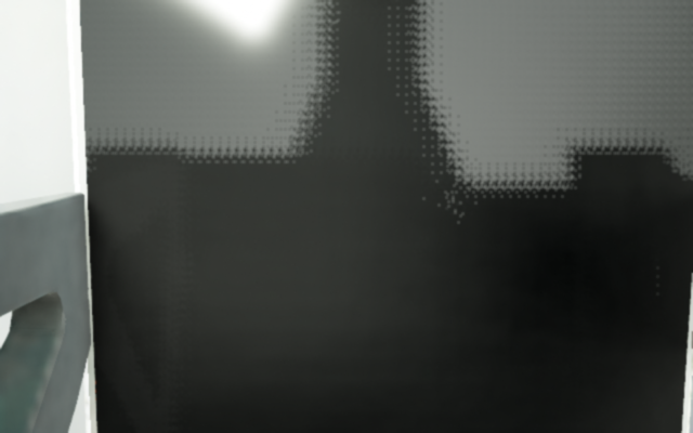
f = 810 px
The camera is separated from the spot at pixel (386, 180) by 10 cm.
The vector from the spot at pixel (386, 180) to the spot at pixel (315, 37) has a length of 2 cm.
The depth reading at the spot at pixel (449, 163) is 10 cm.
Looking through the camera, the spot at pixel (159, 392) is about 10 cm away.
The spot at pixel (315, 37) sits 10 cm from the camera.
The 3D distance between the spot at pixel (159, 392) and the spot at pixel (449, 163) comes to 5 cm.
